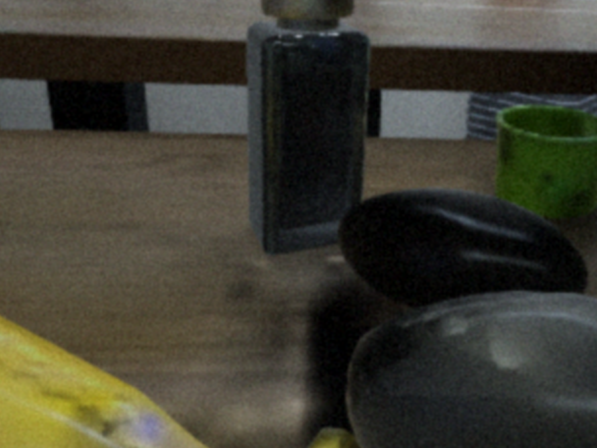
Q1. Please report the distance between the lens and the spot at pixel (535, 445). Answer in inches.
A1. About 3.7 inches

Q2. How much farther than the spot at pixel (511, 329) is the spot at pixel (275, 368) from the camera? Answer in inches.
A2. About 2.9 inches

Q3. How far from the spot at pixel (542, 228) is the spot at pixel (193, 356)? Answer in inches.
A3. About 3.9 inches

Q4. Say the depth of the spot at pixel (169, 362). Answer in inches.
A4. About 7.1 inches

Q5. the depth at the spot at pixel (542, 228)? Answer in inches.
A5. About 6.8 inches

